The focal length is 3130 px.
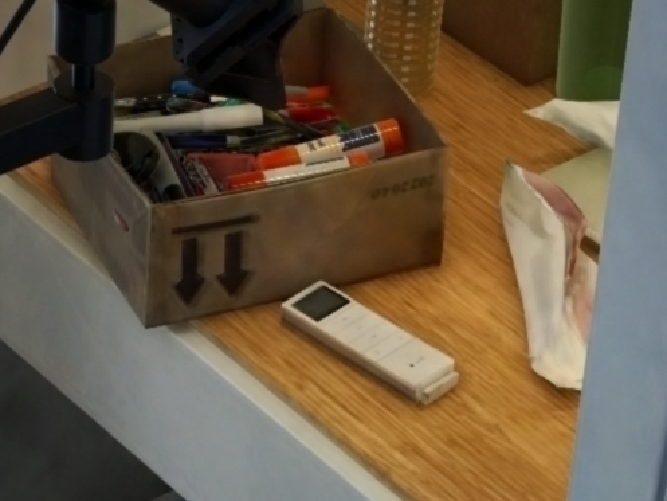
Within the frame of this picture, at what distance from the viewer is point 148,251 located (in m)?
2.153

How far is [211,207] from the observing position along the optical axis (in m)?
2.148

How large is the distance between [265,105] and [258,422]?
225mm

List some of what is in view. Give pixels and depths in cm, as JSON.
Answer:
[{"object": "white crumpled sheet", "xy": [593, 125], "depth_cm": 236.7}, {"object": "crumpled white packaging", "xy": [562, 297], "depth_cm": 221.1}, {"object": "white remote control", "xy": [389, 359], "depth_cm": 215.6}]

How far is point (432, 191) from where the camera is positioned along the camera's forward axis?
222.7 centimetres

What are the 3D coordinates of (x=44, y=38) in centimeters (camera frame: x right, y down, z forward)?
(-22.2, -16.3, 240.6)

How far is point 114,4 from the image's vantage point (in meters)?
1.357

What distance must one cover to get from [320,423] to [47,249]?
0.961 ft

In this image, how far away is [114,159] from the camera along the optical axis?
217.3 centimetres

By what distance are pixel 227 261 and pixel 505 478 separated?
0.841 ft

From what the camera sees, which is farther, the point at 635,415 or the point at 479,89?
the point at 479,89

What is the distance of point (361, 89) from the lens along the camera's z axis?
2.326 meters

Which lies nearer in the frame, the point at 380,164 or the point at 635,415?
the point at 635,415

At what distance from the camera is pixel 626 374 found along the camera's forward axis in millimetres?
1631

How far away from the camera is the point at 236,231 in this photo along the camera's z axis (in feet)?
7.122

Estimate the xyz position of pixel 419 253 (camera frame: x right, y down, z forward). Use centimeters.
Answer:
(6.2, 0.2, 225.5)

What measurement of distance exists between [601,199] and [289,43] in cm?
26.2

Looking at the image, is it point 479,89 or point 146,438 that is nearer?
point 146,438
